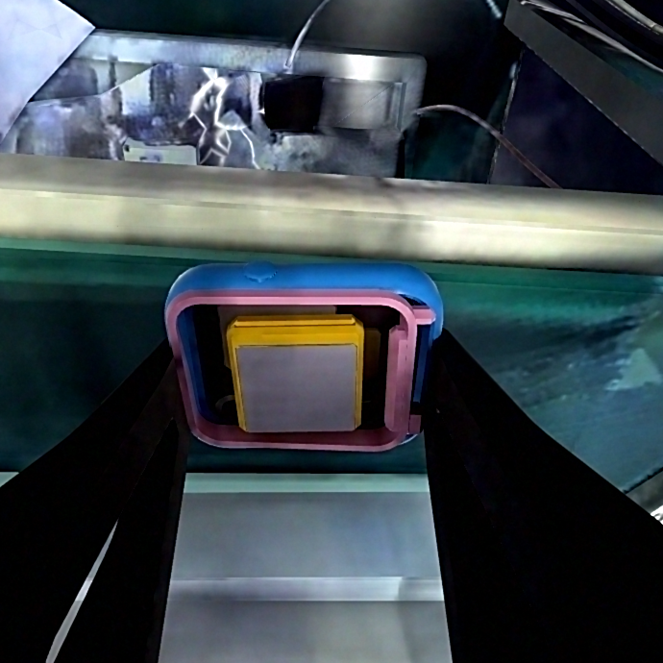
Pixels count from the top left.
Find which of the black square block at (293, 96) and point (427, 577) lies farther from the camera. the black square block at (293, 96)
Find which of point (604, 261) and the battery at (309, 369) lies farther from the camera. point (604, 261)
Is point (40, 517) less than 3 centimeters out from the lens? nope
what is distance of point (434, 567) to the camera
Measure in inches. 6.0 inches
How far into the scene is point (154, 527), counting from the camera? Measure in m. 0.098 meters
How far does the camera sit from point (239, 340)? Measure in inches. 3.9 inches
